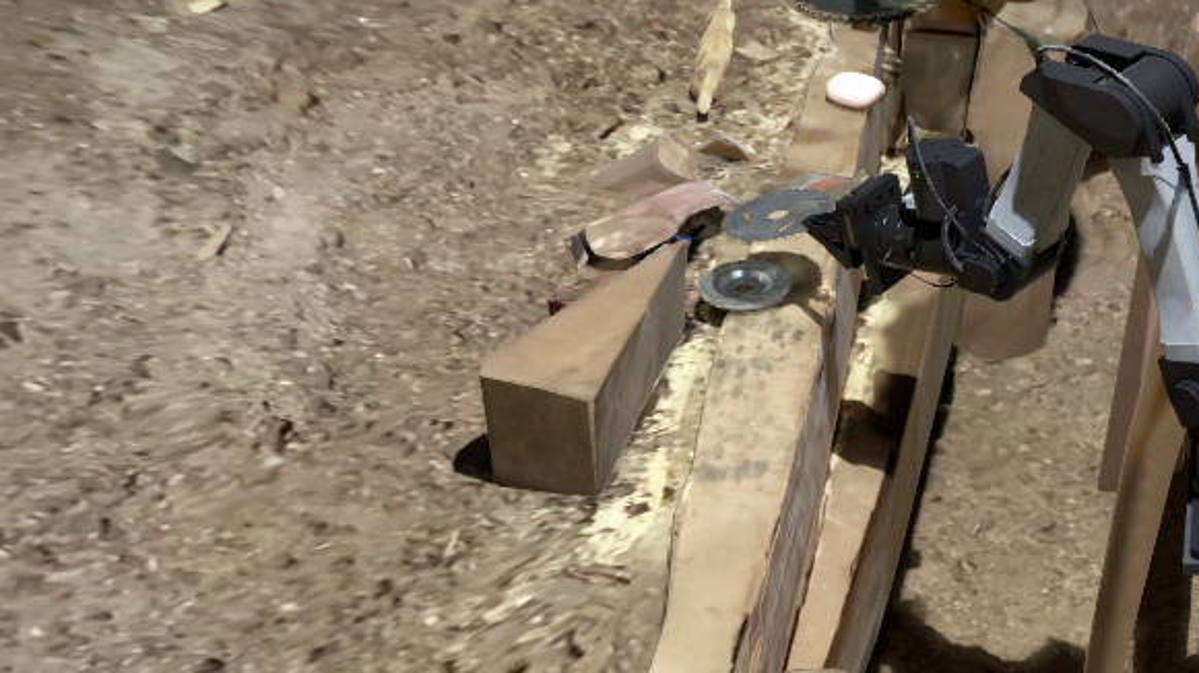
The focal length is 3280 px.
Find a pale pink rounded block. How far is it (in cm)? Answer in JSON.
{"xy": [857, 89], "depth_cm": 354.3}
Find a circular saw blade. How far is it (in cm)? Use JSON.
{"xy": [805, 207], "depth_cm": 318.9}
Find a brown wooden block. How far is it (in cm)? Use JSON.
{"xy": [578, 432], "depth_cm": 298.4}
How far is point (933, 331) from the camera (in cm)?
351.3
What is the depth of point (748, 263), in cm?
328.0
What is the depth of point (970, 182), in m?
2.981
